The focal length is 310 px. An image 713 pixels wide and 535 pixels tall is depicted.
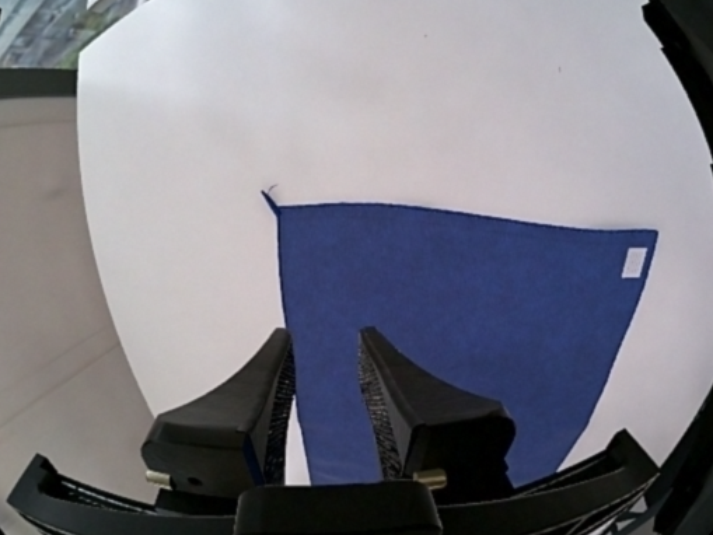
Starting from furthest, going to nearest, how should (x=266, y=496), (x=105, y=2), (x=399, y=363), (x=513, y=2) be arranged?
(x=105, y=2)
(x=513, y=2)
(x=399, y=363)
(x=266, y=496)

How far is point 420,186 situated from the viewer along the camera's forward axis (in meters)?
0.188

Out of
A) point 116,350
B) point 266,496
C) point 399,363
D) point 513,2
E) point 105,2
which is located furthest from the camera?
point 116,350

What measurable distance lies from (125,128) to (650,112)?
0.438m

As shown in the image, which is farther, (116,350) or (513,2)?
(116,350)

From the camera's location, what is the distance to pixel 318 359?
25.0cm

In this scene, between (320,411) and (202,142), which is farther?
(320,411)

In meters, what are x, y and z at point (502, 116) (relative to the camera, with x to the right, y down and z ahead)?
(0.089, -0.091, 0.161)

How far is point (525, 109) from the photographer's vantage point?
0.155 metres

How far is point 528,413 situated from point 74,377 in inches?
33.61

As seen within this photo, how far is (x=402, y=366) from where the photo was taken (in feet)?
0.283

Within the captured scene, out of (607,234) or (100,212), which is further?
(100,212)

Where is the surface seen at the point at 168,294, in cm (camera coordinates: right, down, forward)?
(-18.7, 2.8, 27.4)

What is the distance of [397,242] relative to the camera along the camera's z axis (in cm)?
20.3

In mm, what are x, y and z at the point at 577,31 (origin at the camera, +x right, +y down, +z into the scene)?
(145, -151, 125)

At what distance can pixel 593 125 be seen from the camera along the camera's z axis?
14.5cm

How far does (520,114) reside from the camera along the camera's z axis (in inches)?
6.19

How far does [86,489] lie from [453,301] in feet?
0.700

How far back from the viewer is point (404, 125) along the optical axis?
177 millimetres

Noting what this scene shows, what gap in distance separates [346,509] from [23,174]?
76.8cm

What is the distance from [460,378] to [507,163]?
0.525 feet

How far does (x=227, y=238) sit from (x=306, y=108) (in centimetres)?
11.8

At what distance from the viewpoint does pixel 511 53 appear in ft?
0.475
